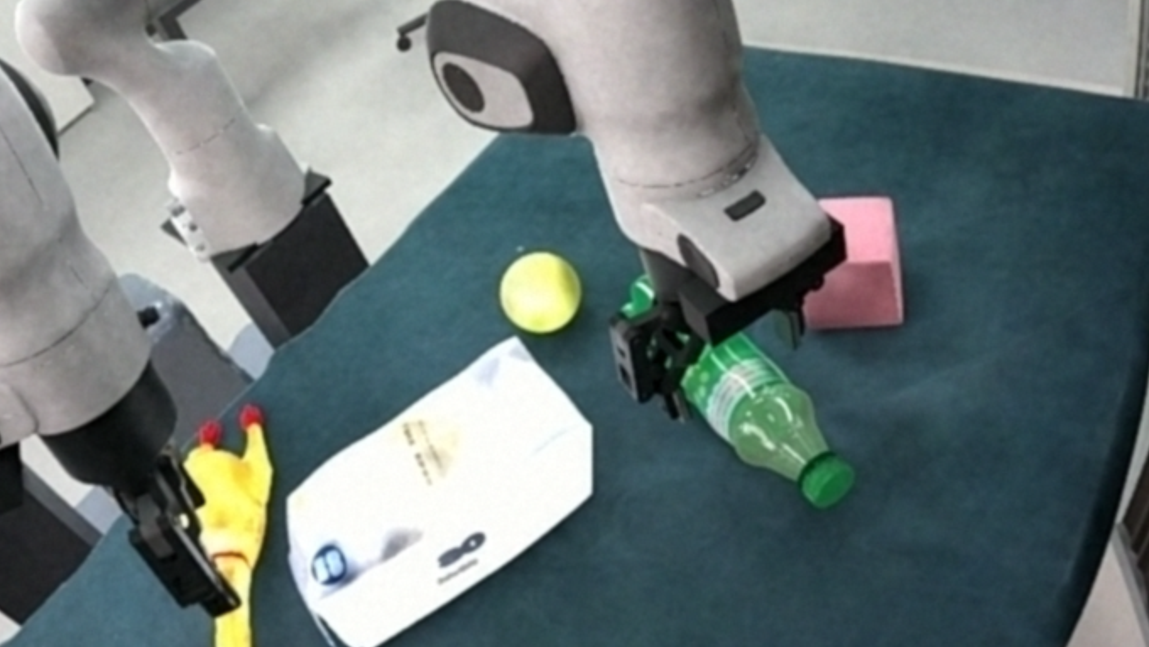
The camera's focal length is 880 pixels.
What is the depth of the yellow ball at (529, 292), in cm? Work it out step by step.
True size ≈ 6.4 cm
Edges: (501, 292), (579, 292)
Apparent size = 579 − 501 = 78 px
Distance = focal length × true size / apparent size = 880 × 6.4 / 78 = 72.2 cm
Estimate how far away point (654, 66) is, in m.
0.383
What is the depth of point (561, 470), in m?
0.539
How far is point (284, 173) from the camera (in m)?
1.018
